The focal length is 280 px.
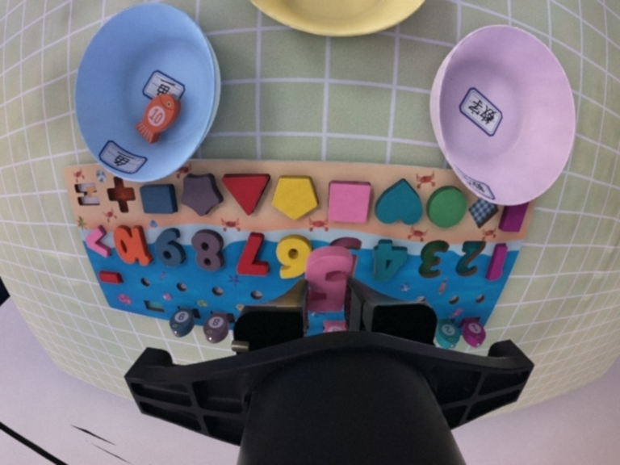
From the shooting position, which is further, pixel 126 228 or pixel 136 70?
pixel 126 228

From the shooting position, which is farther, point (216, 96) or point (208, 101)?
point (208, 101)

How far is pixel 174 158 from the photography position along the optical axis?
0.176m

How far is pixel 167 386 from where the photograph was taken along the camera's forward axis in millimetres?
76

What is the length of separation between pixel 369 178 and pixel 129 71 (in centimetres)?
20.7

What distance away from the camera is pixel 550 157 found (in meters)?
0.149

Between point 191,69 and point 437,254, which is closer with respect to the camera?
point 191,69

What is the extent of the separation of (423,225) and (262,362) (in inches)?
7.07

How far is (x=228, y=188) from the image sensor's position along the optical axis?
196mm

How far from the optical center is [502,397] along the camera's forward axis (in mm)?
77

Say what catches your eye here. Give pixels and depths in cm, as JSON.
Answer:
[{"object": "blue bowl", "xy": [151, 64], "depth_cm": 16.1}, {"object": "pink bowl", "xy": [517, 145], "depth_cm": 17.5}]

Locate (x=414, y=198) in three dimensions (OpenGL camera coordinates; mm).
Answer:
(76, 24, -193)

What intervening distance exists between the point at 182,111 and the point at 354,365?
20.0 cm

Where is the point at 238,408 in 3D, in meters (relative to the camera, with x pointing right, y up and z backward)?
(-0.023, -0.055, -0.074)

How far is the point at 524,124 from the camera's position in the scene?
167 millimetres

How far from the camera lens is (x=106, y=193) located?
206mm

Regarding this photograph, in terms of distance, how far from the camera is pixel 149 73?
0.164 m

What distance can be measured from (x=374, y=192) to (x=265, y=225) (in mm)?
87
